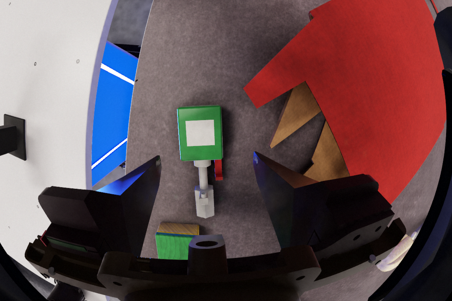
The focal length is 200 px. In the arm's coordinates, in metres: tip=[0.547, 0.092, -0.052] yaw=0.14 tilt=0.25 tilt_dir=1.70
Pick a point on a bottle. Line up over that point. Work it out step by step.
Bottle: pixel (202, 134)
Going straight down, the gripper lands at: (207, 150)
Error right in the image ≈ -0.003 m
Error up in the image ≈ 0.015 m
Image right, in the arm's axes = (cos(yaw), sin(yaw)) = (cos(0.14), sin(0.14)) = (0.990, 0.140)
Image up, in the arm's axes = (-sin(yaw), cos(yaw)) = (-0.140, 0.990)
Move = error right × image right + error up × image up = -0.003 × (0.990, 0.140) + 0.015 × (-0.140, 0.990) = (-0.005, 0.014) m
Goal = tip + move = (0.547, 0.092) + (-0.005, 0.014) = (0.542, 0.106) m
Length of the move = √((-0.005)² + 0.014²) = 0.015 m
Lined up before moving (within 0.02 m)? 0.015 < 0.02, so yes
